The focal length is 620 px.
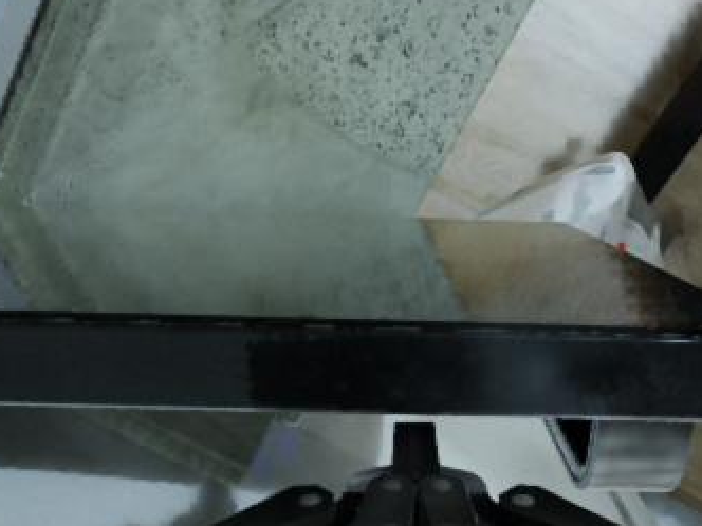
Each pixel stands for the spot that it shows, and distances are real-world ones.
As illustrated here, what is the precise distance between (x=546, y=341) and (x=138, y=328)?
0.349 ft

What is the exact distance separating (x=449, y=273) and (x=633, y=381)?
3.30 inches

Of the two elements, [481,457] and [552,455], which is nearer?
[481,457]

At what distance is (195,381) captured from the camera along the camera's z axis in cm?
17.0

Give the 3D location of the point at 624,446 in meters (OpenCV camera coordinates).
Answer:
(0.087, 0.058, 0.187)

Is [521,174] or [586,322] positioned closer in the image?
[586,322]

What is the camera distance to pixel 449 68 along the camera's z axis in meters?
0.41

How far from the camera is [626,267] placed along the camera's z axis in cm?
24.4

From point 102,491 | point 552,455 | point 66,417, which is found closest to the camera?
point 102,491

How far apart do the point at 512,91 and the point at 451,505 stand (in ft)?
3.93

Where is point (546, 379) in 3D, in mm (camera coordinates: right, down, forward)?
(52, 31, 160)

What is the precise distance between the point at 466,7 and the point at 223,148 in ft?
0.60

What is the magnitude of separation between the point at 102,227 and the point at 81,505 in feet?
0.46

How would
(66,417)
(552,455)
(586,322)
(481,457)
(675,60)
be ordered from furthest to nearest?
1. (675,60)
2. (552,455)
3. (481,457)
4. (66,417)
5. (586,322)

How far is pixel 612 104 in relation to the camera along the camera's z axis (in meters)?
1.21

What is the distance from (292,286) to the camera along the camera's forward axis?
0.673ft

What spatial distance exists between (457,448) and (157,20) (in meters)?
0.43

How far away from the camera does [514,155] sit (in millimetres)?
1248

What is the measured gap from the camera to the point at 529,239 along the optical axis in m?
0.32

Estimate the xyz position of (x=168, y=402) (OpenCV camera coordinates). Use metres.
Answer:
(-0.049, 0.038, 0.172)

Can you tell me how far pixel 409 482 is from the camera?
0.473ft

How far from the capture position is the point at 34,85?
0.44 m

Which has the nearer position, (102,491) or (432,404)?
(432,404)
